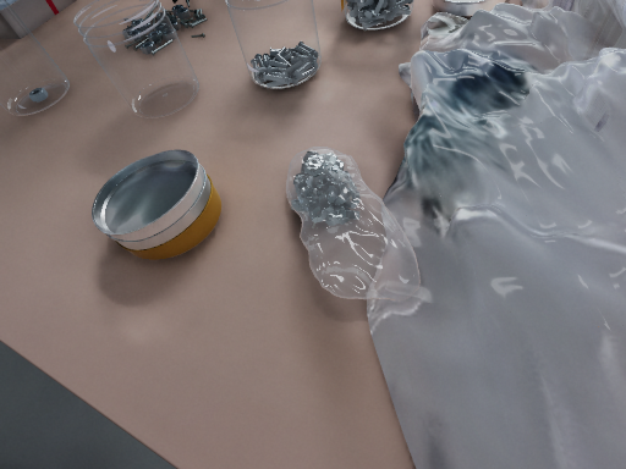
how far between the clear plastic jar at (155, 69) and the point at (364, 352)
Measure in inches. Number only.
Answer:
12.7
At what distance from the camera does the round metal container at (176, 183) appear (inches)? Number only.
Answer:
10.6
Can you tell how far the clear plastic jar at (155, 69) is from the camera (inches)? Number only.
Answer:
13.3
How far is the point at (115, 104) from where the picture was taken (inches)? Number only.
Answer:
16.4
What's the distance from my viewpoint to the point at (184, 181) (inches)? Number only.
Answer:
10.6
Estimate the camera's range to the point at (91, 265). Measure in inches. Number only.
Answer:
10.9
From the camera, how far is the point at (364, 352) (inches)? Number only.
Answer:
8.0
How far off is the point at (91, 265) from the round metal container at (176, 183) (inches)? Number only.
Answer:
3.8
